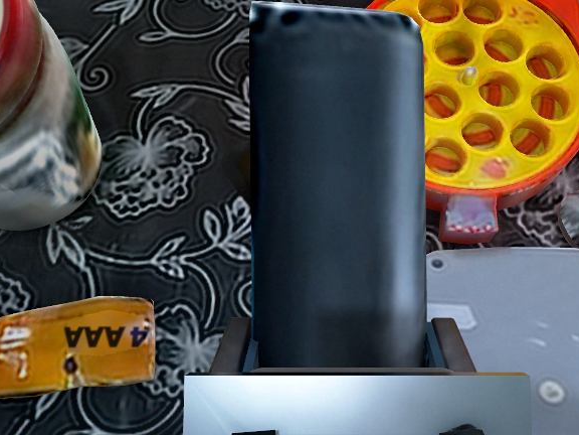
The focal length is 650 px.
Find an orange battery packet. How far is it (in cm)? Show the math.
Position in the image: (59, 347)
Endpoints: (64, 303), (75, 387)
Apparent span = sqrt((75 - 64)**2 + (387 - 303)**2) = 85 px
True span ~ 4.4 cm
Distance from the camera = focal length * true span / apparent span = 650 * 4.4 / 85 = 33.6 cm
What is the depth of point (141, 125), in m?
0.38
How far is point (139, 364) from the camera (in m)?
0.33
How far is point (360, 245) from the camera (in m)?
0.15
